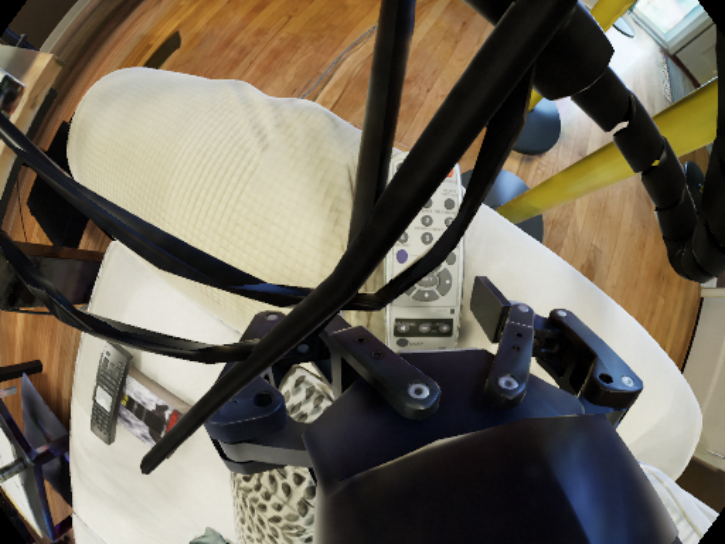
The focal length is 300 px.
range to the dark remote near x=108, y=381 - 306 millimetres
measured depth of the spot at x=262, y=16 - 897 millimetres
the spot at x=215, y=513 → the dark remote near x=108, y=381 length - 296 millimetres
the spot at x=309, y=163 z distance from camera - 184 millimetres
